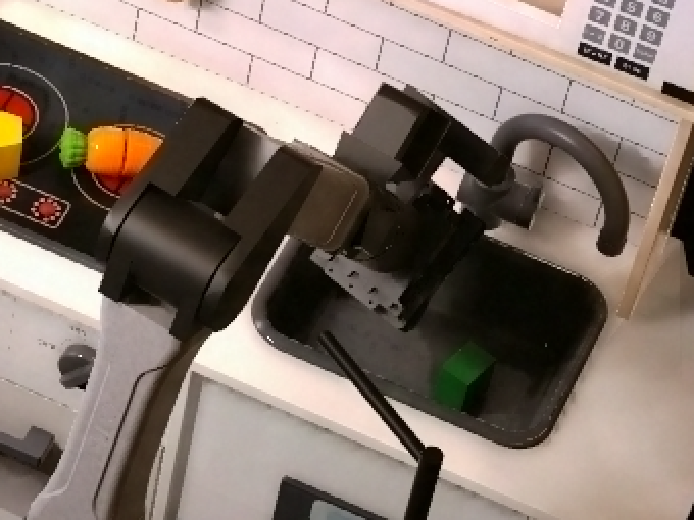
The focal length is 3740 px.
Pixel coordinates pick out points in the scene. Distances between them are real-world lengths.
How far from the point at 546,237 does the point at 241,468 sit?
294 millimetres

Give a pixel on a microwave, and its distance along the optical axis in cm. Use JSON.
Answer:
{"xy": [631, 25], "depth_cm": 259.2}

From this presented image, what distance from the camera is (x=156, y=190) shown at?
233.3 cm

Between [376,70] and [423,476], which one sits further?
[376,70]

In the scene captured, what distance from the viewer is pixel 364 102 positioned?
289.4 cm

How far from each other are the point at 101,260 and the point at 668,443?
1.951 feet

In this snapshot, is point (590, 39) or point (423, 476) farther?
point (590, 39)

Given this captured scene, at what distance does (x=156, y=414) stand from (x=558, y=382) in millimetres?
497

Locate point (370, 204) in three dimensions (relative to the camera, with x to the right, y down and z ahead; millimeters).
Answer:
(16, -38, 2554)

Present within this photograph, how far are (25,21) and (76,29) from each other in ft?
0.133

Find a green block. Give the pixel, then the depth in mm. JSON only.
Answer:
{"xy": [464, 380], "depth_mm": 2803}

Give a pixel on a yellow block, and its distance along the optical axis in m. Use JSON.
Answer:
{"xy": [3, 139], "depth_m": 2.801}

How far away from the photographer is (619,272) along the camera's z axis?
2.866 m

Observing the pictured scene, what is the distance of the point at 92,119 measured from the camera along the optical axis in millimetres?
2882

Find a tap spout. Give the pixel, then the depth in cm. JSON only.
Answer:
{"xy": [611, 184], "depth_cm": 275.6}

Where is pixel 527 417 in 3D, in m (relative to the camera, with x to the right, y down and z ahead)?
(0.137, 0.119, 2.833)

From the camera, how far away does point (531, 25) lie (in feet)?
8.620

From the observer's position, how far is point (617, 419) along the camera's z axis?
277.4 cm

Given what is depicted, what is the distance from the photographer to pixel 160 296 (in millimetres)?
2330

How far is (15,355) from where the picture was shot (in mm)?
2848
